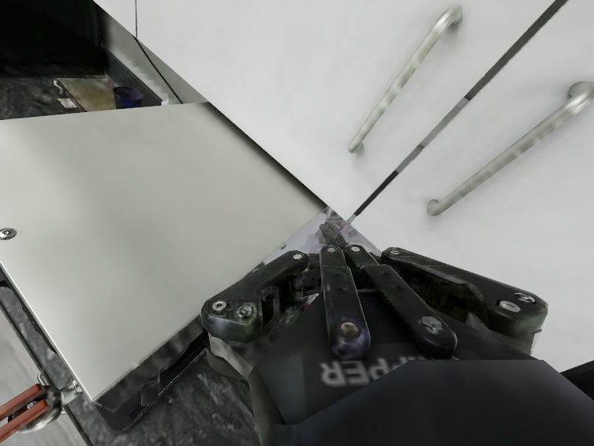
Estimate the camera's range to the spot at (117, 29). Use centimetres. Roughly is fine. 81 cm.
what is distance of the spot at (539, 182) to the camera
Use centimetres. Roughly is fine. 18 cm.
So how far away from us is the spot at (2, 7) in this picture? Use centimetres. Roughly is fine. 61 cm.
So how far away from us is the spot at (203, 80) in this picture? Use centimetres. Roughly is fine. 29 cm.
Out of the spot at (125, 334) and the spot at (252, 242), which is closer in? The spot at (125, 334).
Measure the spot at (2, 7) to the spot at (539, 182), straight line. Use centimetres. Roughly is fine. 128 cm.
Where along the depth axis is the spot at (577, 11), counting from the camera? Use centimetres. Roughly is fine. 14 cm.
